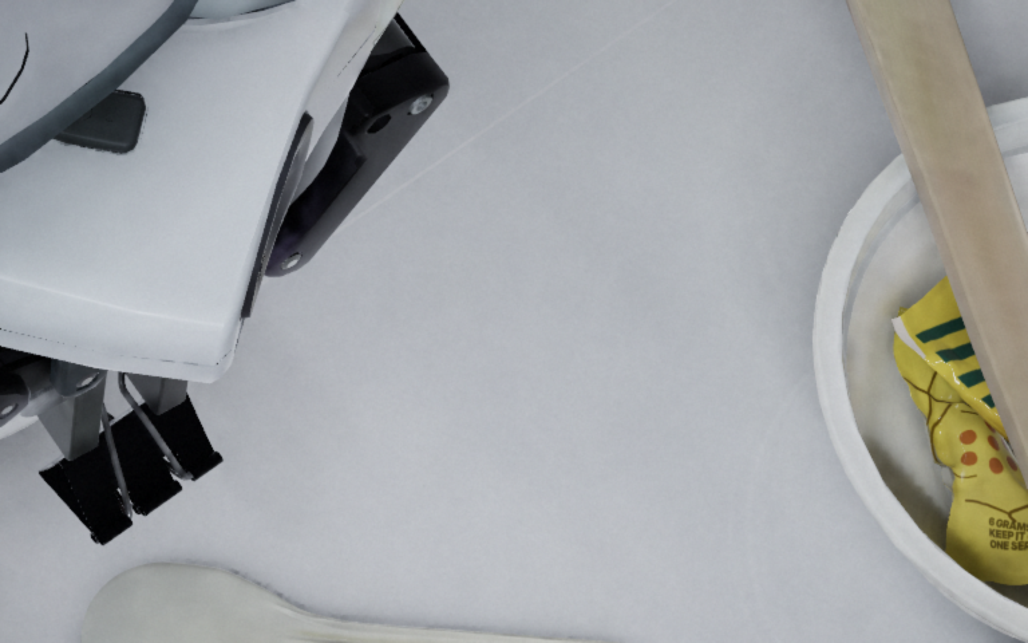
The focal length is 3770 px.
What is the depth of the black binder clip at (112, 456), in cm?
79.1
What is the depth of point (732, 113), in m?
0.992
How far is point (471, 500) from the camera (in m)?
0.929
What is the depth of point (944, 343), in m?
0.938
